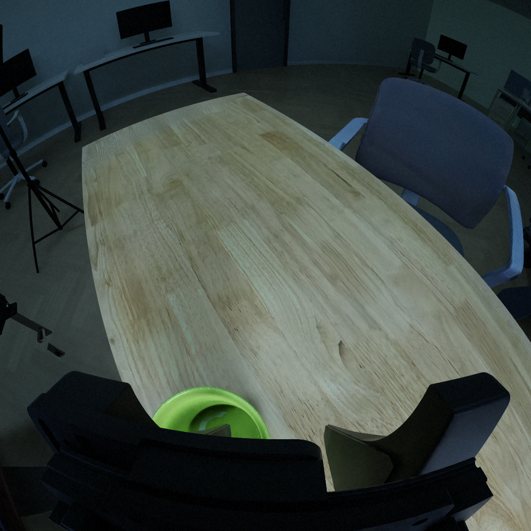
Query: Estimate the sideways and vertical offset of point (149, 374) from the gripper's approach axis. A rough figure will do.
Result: The gripper should go 14cm to the left and 5cm down.
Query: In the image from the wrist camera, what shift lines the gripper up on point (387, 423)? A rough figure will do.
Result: Approximately 12cm to the right and 9cm down.
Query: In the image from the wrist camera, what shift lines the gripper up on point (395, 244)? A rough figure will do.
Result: Approximately 18cm to the right and 7cm up.
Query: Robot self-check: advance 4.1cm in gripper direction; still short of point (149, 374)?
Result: Yes
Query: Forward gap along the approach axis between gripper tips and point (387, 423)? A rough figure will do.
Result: 7cm from the fingertips.
